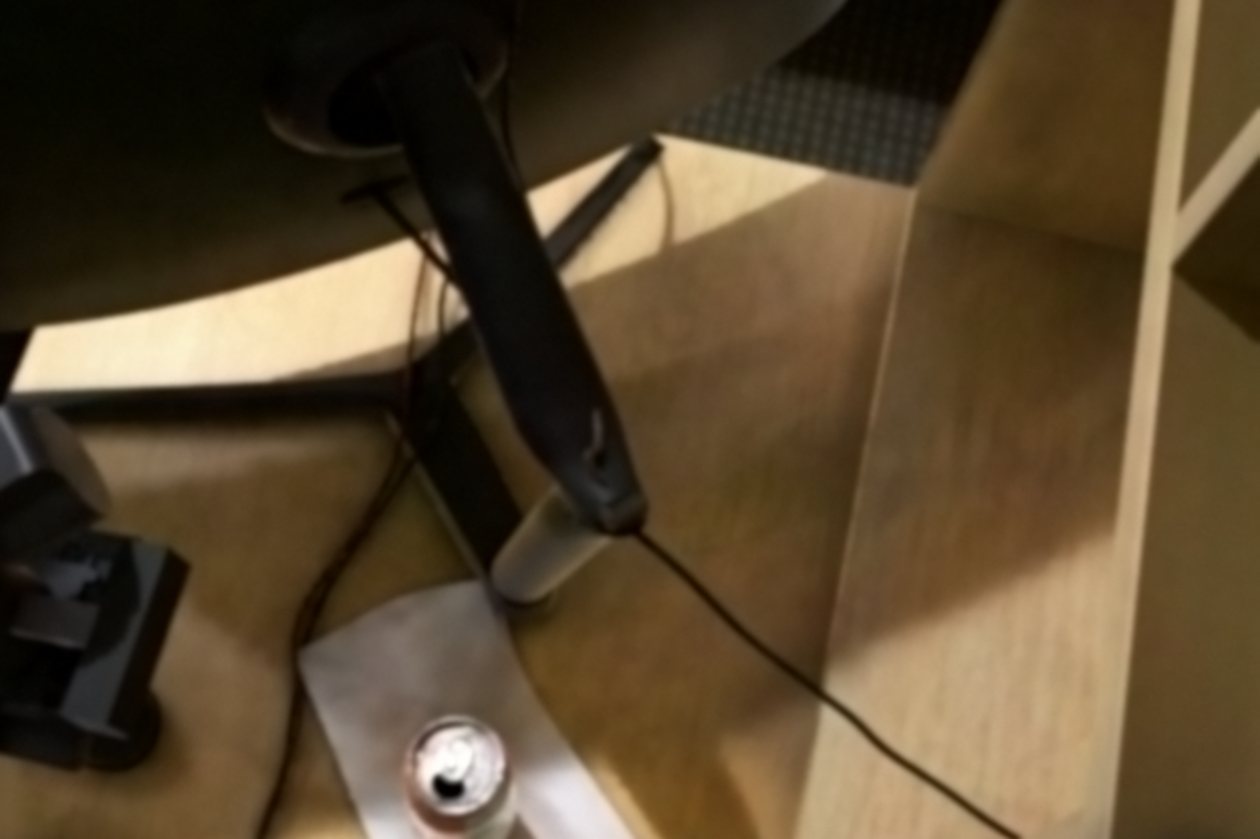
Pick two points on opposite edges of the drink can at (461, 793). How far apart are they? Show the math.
Actual span ≈ 6.3 cm
Edges: (405, 793), (516, 793)
Span in pixels = 516 - 405 = 111 px
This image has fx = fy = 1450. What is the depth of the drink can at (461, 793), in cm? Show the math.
Distance = focal length × actual span / span in pixels = 1450 × 6.3 / 111 = 82.3 cm
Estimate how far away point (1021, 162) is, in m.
0.987
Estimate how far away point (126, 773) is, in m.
0.910
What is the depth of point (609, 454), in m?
0.681
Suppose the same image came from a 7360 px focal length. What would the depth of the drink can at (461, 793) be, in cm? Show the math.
Distance = focal length × actual span / span in pixels = 7360 × 6.3 / 111 = 417.7 cm
